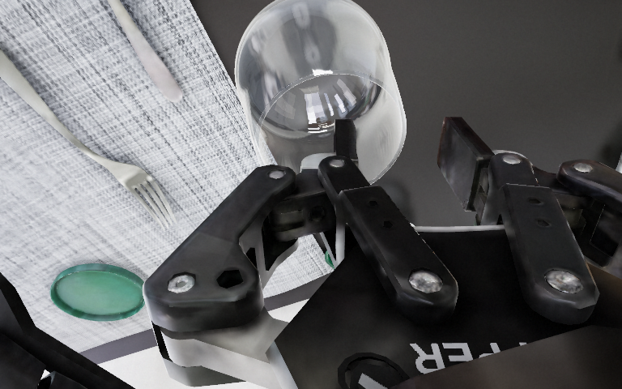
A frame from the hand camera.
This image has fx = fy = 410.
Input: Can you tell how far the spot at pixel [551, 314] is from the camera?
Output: 7.3 cm
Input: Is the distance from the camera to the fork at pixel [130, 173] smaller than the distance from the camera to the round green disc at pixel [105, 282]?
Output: Yes
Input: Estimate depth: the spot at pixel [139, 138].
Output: 29.6 cm
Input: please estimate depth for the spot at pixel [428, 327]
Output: 7.4 cm
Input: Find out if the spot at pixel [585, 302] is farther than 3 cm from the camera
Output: Yes
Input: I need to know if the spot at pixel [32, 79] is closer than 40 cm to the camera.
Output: Yes
